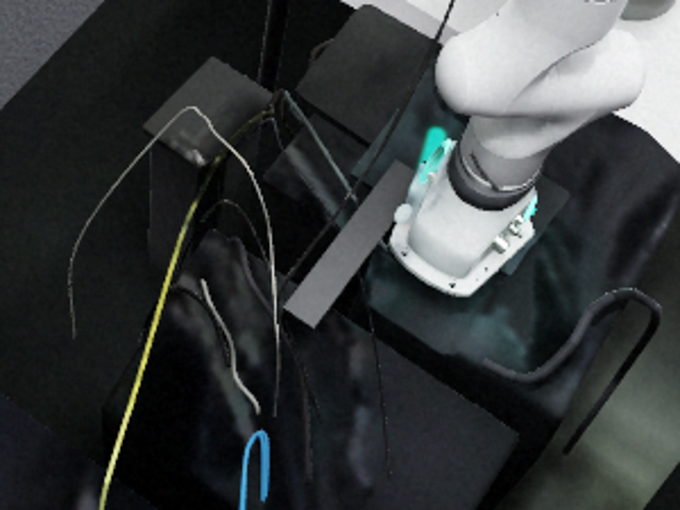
Which object lies further away from the lens, the point at (452, 495) or the point at (5, 196)? Answer in JSON.
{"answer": "point at (5, 196)"}
When you look at this photo, can you tell me which of the two, the point at (517, 291) or the point at (248, 153), is positioned farther away from the camera that took it? Answer in JSON.
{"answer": "point at (248, 153)"}
Depth reading at the point at (289, 225)? Answer in meters. Answer in JSON.
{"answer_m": 2.07}
What distance separates the point at (180, 137) from the camera? Answer in meters. Answer in JSON.
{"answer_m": 2.26}
Checking: how far is the point at (554, 236) from my camera right now? Answer in meters. Answer in JSON.
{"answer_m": 1.98}
